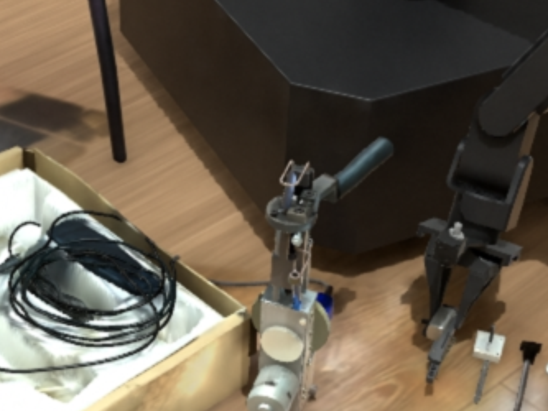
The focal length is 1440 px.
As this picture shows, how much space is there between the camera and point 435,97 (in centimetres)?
153.3

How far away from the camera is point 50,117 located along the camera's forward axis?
6.155 ft

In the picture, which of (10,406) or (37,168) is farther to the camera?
(37,168)

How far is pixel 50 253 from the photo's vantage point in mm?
1547

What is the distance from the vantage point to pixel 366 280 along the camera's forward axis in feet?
5.426

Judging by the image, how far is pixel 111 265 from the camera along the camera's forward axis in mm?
1511

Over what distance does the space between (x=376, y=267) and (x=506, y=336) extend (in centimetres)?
17.4

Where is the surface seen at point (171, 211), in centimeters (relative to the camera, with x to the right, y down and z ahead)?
(-12.3, 0.7, 173.5)

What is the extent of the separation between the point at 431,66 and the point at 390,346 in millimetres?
305

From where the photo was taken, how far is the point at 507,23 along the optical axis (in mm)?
1625

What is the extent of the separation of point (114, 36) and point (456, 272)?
0.652m

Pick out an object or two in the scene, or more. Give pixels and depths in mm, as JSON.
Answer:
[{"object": "coiled black cable", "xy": [30, 275], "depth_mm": 1489}, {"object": "tufting gun", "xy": [280, 388], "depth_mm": 1412}]

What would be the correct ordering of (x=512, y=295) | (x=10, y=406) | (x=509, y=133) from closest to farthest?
(x=10, y=406), (x=509, y=133), (x=512, y=295)

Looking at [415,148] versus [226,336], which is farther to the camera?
[415,148]

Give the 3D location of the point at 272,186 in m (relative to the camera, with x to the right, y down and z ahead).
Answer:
(-0.002, -0.021, 1.624)

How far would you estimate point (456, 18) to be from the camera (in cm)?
162.9

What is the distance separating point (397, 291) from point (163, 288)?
0.300 metres

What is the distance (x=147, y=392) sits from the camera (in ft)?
4.523
